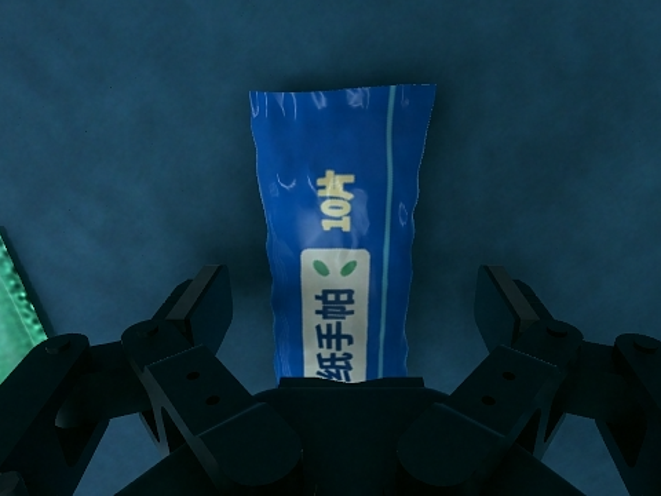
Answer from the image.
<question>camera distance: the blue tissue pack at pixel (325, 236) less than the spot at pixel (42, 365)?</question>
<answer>No.</answer>
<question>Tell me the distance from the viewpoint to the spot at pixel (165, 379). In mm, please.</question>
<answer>90 millimeters.</answer>
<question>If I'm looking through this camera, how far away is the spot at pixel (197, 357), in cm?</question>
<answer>9.6 centimeters.</answer>
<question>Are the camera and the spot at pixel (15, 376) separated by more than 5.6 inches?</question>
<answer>No.</answer>
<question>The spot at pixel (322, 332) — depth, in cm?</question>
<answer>14.2 centimeters.</answer>
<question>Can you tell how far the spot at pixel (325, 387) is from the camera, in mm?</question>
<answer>95 millimeters.</answer>
